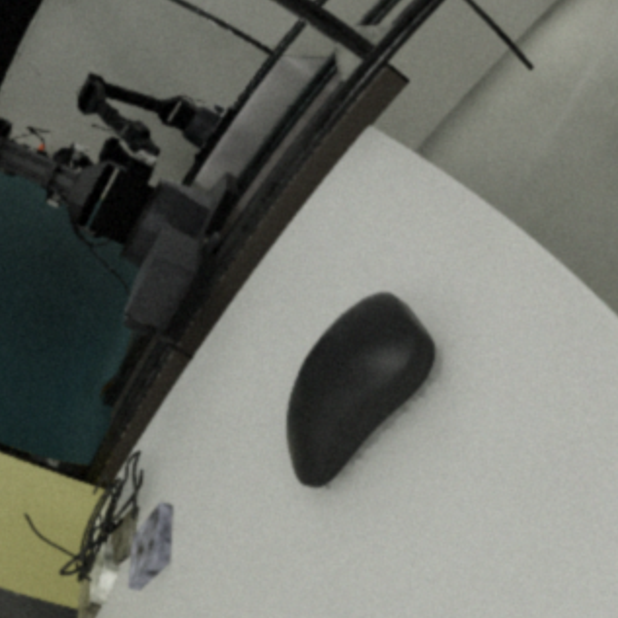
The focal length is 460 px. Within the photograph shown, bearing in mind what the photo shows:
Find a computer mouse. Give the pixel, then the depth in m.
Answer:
[363, 377], 0.189 m

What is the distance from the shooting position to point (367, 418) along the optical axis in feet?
0.634

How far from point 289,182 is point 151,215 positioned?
0.630 ft

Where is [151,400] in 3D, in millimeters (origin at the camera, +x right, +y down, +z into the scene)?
(-213, 118, 586)

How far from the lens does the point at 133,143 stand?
1135mm

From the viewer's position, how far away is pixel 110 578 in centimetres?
41.4

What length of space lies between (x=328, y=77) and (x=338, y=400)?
1.679 ft

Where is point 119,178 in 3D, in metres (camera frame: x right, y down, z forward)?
(-0.243, -0.184, 0.565)

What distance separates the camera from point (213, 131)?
1325 mm

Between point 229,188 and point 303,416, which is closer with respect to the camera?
point 303,416

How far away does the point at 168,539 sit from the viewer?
33.7 centimetres

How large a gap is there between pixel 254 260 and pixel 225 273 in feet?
0.120

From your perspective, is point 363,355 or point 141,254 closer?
point 363,355

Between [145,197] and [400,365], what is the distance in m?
0.504

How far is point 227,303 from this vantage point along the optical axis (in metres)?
0.530

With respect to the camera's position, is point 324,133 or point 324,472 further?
point 324,133

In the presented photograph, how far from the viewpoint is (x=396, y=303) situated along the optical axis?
20.8 cm

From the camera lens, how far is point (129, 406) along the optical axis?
59.8cm
